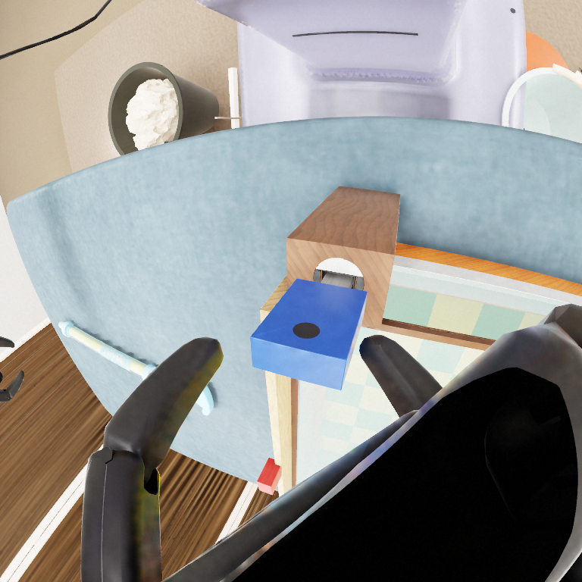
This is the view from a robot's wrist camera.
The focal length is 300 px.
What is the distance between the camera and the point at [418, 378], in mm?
76 mm, roughly.
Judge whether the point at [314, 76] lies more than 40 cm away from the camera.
yes
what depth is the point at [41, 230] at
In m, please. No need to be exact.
The point at [41, 230] sits about 0.41 m away.
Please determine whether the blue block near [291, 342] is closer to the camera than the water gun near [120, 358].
yes
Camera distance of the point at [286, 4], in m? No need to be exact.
It's 0.17 m away.
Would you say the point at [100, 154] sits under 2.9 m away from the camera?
yes
